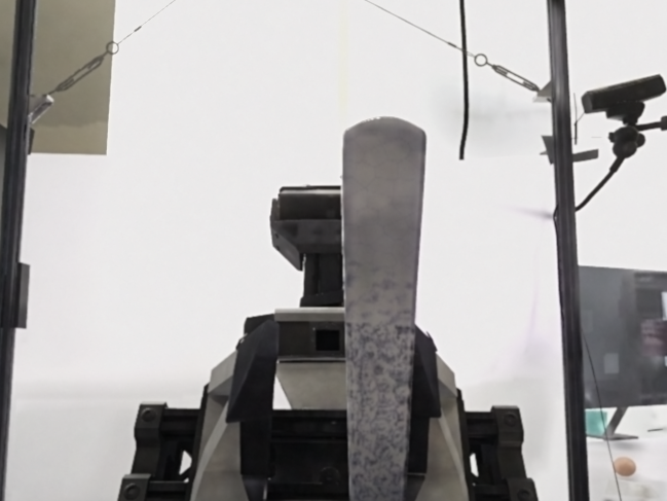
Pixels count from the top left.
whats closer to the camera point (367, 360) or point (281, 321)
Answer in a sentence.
It's point (367, 360).

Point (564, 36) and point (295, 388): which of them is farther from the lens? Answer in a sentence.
It would be point (564, 36).

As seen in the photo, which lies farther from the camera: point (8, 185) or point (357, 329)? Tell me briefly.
Point (8, 185), by depth.

